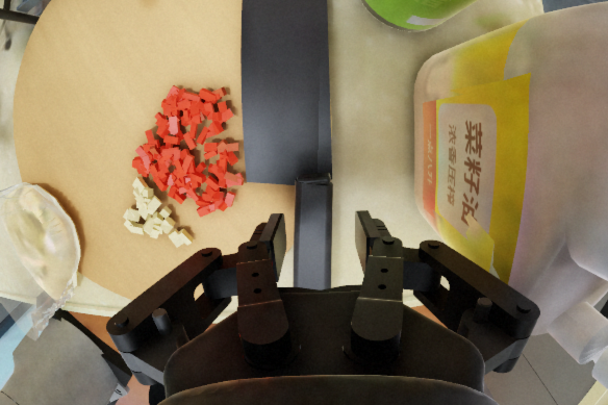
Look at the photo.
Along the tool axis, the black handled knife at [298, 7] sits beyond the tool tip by 42 millimeters.
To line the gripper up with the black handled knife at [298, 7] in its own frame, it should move 13 millimeters left and 134 millimeters up.
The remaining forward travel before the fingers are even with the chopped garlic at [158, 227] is 32 millimeters.
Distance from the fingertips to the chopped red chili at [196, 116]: 109 millimeters.
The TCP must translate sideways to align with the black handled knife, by 13 millimeters left.
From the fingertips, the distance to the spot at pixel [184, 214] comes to 111 millimeters.
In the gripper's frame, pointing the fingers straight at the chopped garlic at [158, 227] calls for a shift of 122 millimeters left and 12 millimeters down.
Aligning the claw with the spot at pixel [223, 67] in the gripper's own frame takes 63 millimeters left and 97 millimeters up.
